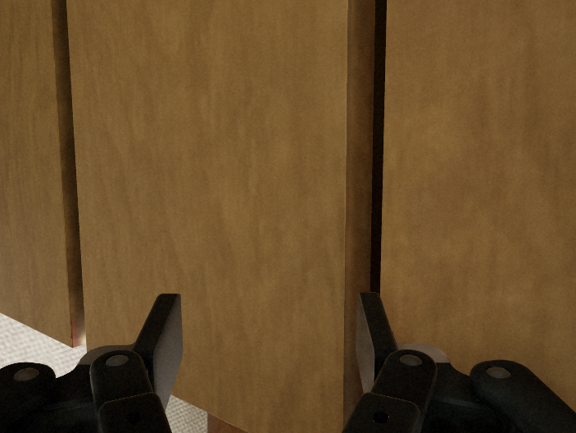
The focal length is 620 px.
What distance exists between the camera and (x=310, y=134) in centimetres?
23.6

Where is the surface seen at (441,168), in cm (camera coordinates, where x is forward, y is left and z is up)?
(20.4, -5.0, 1.6)

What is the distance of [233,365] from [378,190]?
0.108m

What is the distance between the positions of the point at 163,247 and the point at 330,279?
10.9cm

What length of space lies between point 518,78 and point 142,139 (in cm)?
19.4

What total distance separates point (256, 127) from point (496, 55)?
0.104 meters

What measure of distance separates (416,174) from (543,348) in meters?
0.067

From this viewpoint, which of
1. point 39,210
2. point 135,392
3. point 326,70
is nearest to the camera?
point 135,392

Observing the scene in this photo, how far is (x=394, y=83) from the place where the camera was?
0.211 metres

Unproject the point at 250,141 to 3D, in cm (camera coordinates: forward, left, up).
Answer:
(26.0, 1.6, 3.2)

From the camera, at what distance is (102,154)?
34.2cm

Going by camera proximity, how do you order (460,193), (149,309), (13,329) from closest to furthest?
(460,193)
(149,309)
(13,329)

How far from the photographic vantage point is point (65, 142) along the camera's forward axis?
374 mm

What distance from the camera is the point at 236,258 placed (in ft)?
0.912

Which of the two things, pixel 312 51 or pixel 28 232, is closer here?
pixel 312 51

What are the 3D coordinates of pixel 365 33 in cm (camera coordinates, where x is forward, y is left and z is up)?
(22.4, -2.9, 6.7)

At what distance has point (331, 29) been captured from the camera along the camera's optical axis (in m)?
0.221

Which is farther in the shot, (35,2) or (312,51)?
(35,2)

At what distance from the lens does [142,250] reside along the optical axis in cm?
32.9

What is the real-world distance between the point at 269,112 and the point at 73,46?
159 mm

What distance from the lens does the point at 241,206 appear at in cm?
27.0

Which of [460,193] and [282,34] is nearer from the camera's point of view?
[460,193]

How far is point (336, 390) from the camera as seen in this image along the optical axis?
24.9 centimetres
